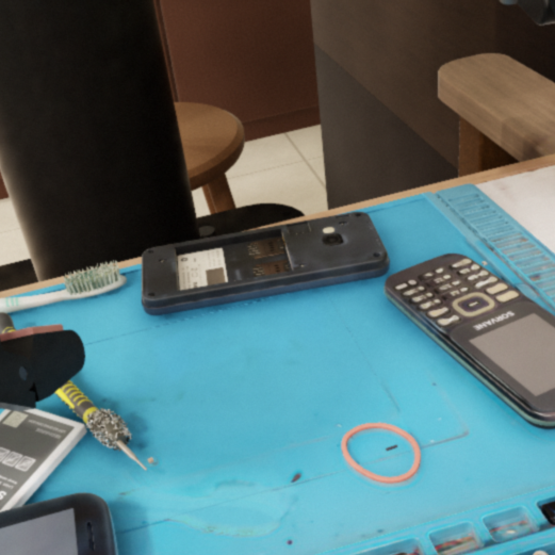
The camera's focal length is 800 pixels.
Quick one: is the orange rubber band at (344, 451) under 5 centimetres wide?
[A] Yes
[B] No
=> A
How far does the orange rubber band at (344, 451) lie from the point of view of this shot?
[A] 62 centimetres
[B] 254 centimetres
[C] 125 centimetres
[D] 30 centimetres
=> D
From the camera, how far is the screwdriver at (109, 428)?
[A] 75 centimetres
[B] 21 centimetres
[C] 32 centimetres
[D] 49 centimetres
=> C
